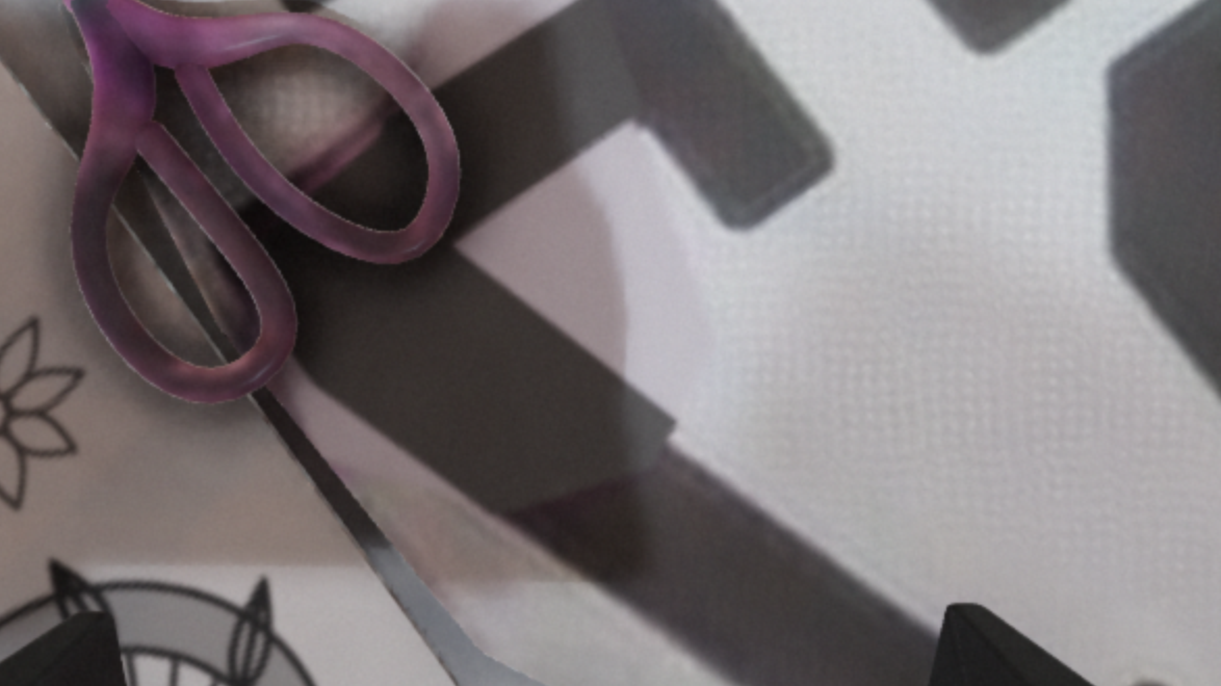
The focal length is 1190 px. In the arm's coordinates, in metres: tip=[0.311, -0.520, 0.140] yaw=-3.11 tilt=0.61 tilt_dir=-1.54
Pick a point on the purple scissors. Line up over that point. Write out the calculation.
Purple scissors: at (117, 86)
Where the gripper would land: (534, 578)
Error right in the image ≈ -0.065 m
Error up in the image ≈ 0.072 m
Image right, in the arm's axes = (cos(yaw), sin(yaw)) = (cos(-3.11), sin(-3.11)) = (-1.000, -0.032)
Image up, in the arm's axes = (-sin(yaw), cos(yaw)) = (0.032, -1.000)
Move = error right * image right + error up * image up = -0.065 * (-1.000, -0.032) + 0.072 * (0.032, -1.000) = (0.067, -0.070) m
Goal = tip + move = (0.311, -0.520) + (0.067, -0.070) = (0.378, -0.590) m
Distance to move = sqrt(0.067^2 + (-0.070)^2) = 0.097 m
Lined up to begin with (within 0.02 m)? 0.097 >= 0.02, so no
